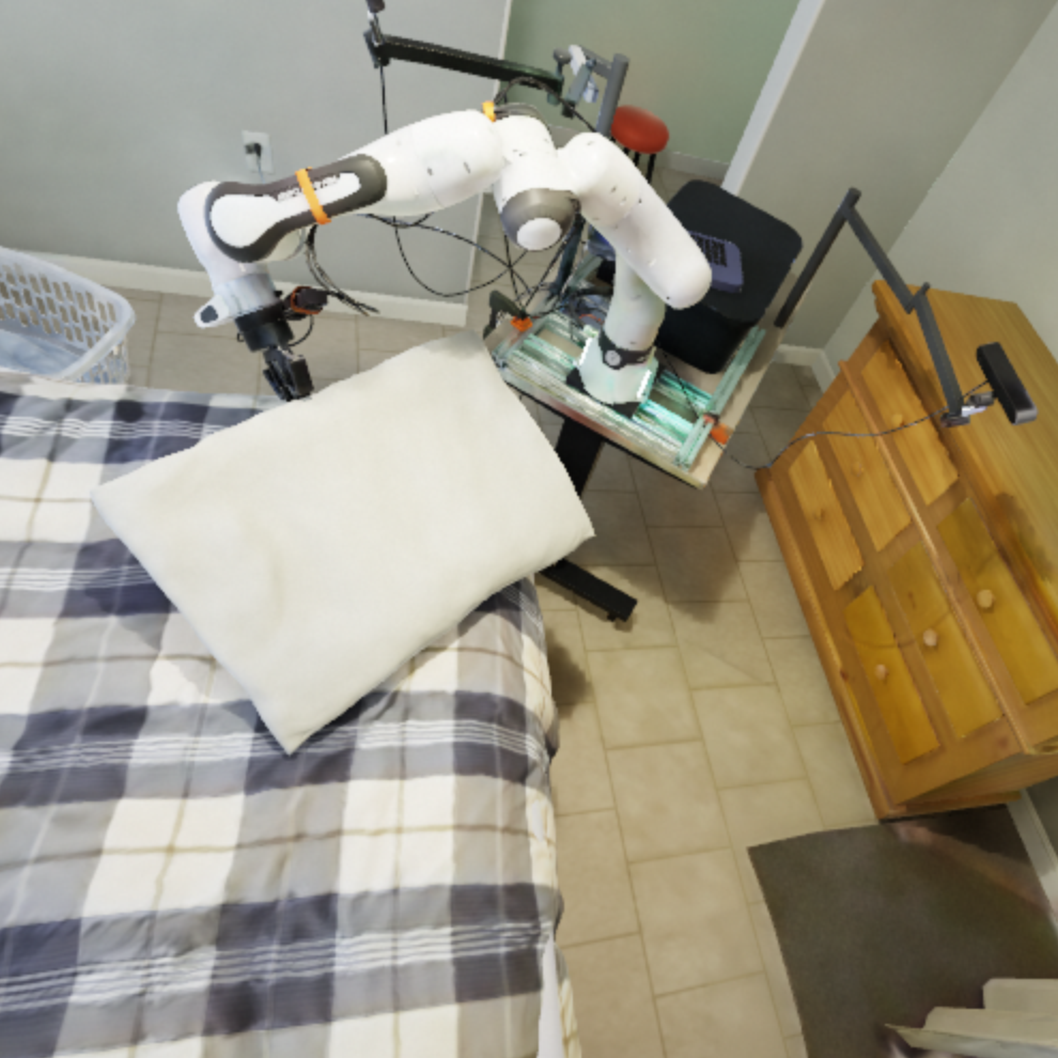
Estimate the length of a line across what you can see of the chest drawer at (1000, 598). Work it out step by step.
Real size ≈ 50.2 cm
Opposite edges: (955, 509), (1048, 694)
Size in the image = sqrt((1048 - 955)^2 + (694 - 509)^2) = 207 px
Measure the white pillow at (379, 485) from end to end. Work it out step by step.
Real size ≈ 69.4 cm
Opposite edges: (188, 623), (511, 391)
Size in the image = sqrt((511 - 188)^2 + (623 - 391)^2) = 398 px
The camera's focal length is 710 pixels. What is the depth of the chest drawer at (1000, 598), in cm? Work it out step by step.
Depth = focal length * real size / size in the image = 710 * 50.2 / 207 = 172.2 cm
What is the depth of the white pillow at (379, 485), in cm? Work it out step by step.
Depth = focal length * real size / size in the image = 710 * 69.4 / 398 = 123.8 cm
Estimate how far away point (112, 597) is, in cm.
112.4
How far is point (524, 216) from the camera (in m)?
1.038
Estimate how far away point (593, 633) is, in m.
2.163
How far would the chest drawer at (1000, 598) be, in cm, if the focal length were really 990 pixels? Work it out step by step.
Depth = focal length * real size / size in the image = 990 * 50.2 / 207 = 240.1 cm
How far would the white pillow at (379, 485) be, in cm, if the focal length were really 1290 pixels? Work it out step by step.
Depth = focal length * real size / size in the image = 1290 * 69.4 / 398 = 224.9 cm
